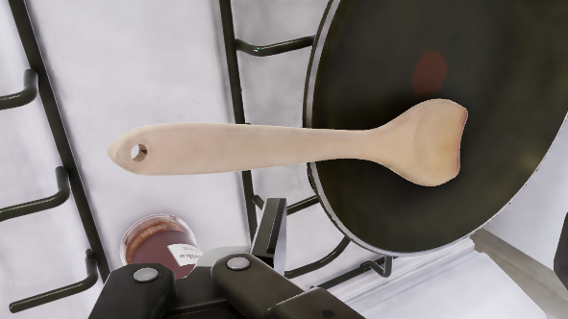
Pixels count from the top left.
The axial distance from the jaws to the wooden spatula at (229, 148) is three inches.
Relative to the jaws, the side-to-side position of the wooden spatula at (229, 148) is three inches to the left.
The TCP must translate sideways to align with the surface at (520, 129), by five inches to the right.
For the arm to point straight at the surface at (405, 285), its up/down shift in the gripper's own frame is eight inches down.
